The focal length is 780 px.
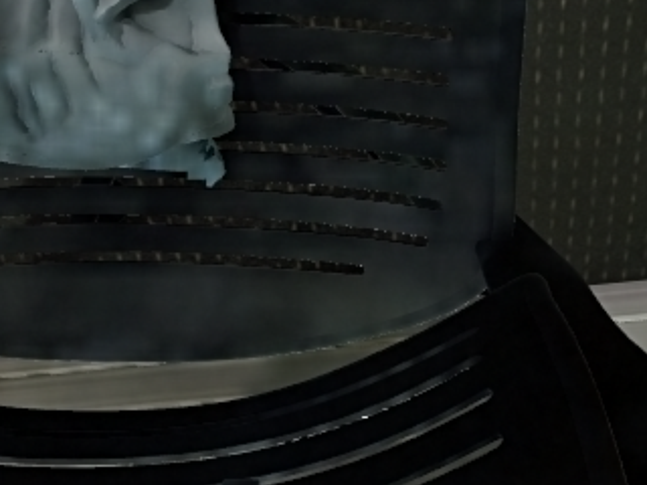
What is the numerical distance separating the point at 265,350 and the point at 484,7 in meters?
0.252

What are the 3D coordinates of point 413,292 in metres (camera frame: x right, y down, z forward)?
(0.058, 0.032, 0.497)

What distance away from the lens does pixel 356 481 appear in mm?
332

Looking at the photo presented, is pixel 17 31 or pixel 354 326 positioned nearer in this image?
pixel 17 31

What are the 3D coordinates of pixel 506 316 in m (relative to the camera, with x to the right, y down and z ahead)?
(0.088, 0.036, 0.371)

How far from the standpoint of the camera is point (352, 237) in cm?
49.8

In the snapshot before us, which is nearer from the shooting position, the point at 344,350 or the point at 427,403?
the point at 427,403

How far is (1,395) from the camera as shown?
2.600 feet

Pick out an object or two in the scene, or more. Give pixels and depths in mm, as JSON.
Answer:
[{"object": "black chair", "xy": [561, 403], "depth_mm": 304}]

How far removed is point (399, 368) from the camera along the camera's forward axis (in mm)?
394

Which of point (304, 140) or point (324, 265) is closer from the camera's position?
point (304, 140)

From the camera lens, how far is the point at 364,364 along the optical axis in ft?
1.354

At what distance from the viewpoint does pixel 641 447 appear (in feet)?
0.959

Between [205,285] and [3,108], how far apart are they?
0.175 metres

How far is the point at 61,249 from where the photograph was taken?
0.510m

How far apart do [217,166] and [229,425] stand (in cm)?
15.5

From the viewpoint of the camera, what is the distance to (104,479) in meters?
0.378

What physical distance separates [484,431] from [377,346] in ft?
1.581
